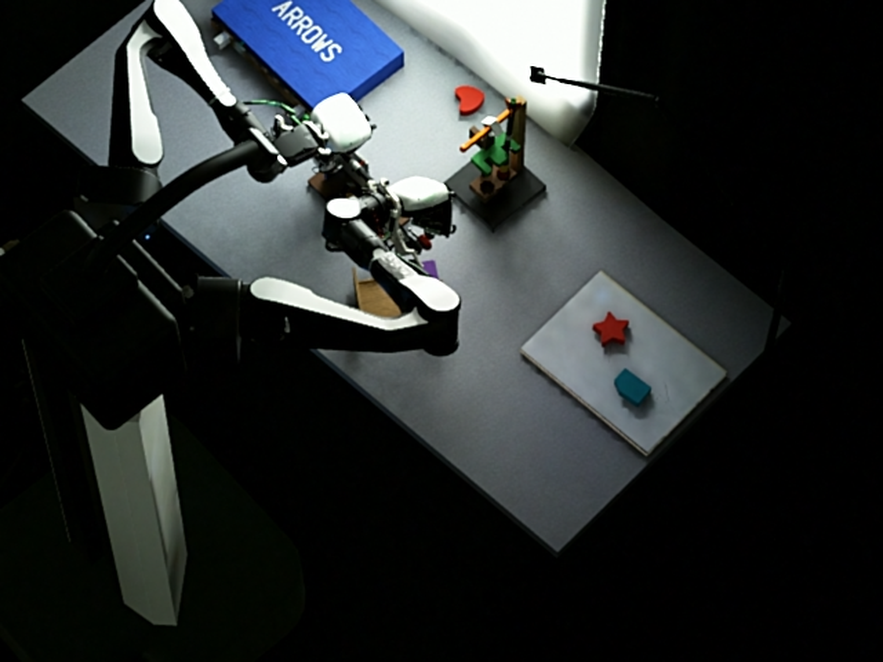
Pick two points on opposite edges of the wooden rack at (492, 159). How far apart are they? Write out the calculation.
Real size ≈ 6.4 cm
Endpoints: (470, 159), (507, 160)
Size in pixels = √((507 - 470)² + (160 - 159)²) = 37 px
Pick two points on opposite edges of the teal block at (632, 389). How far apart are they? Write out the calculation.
Real size ≈ 6.2 cm
Endpoints: (616, 377), (645, 399)
Size in pixels = √((645 - 616)² + (399 - 377)²) = 36 px
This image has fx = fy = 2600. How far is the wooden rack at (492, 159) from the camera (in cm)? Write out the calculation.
Distance = focal length · real size / size in pixels = 2600 · 6.4 / 37 = 449.7 cm
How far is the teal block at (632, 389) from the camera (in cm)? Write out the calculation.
Distance = focal length · real size / size in pixels = 2600 · 6.2 / 36 = 447.8 cm
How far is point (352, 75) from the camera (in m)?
4.676
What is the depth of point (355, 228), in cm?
418.1
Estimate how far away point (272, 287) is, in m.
4.029
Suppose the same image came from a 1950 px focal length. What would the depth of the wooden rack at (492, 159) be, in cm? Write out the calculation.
Distance = focal length · real size / size in pixels = 1950 · 6.4 / 37 = 337.3 cm
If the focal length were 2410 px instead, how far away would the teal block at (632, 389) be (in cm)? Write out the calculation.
Distance = focal length · real size / size in pixels = 2410 · 6.2 / 36 = 415.1 cm
